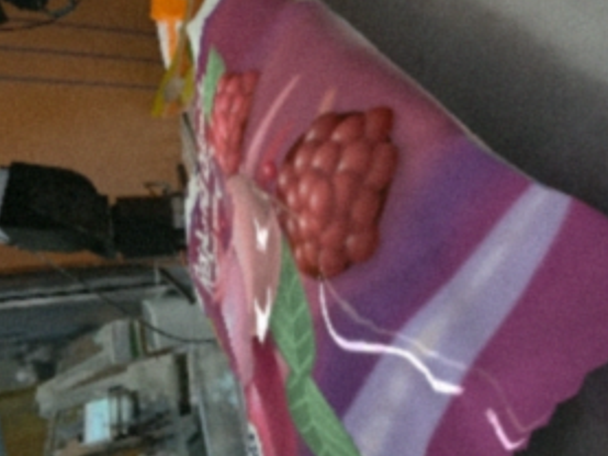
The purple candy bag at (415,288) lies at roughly 6 cm from the camera.
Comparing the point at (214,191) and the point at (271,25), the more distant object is the point at (214,191).
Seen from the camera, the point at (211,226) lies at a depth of 13 cm.
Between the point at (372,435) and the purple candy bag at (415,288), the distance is 2 cm.
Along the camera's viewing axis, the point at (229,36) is 11 cm out.
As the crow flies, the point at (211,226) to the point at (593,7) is 10 cm.
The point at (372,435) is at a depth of 6 cm.
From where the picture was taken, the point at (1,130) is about 76 cm away.
